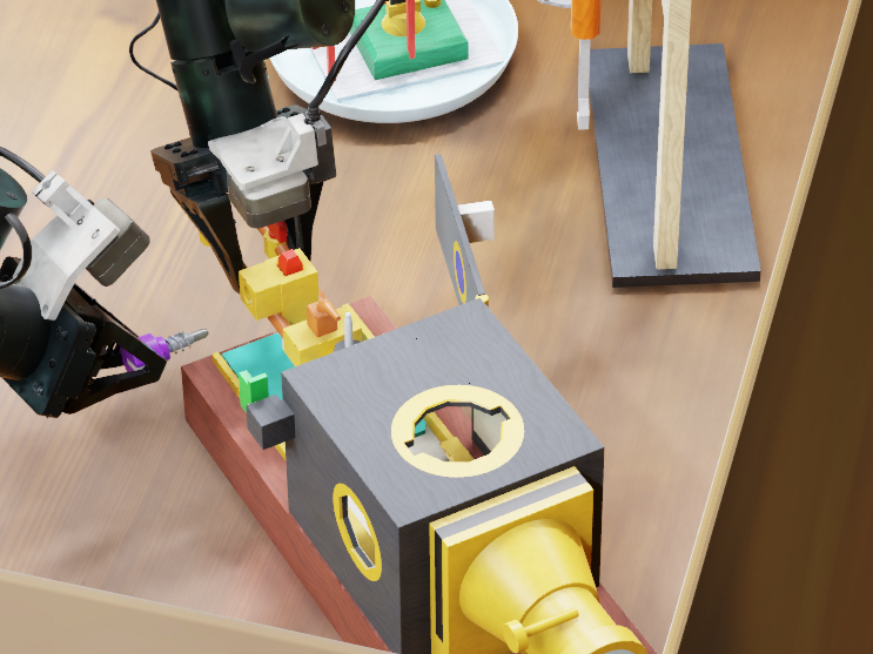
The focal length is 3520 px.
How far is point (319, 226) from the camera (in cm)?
246.0
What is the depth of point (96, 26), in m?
2.633
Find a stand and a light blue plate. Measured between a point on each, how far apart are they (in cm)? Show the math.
Stand: at (657, 118), depth ≈ 250.2 cm
Light blue plate: at (376, 106), depth ≈ 254.2 cm
Offset in the image plane ≈ 19.8 cm
Depth offset = 254.2 − 250.2 = 4.0 cm
Distance = √(offset in the image plane² + depth offset²) = √(19.8² + 4.0²) = 20.2 cm
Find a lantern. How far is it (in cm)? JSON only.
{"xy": [431, 565], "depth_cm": 204.8}
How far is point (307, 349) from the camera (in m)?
2.212
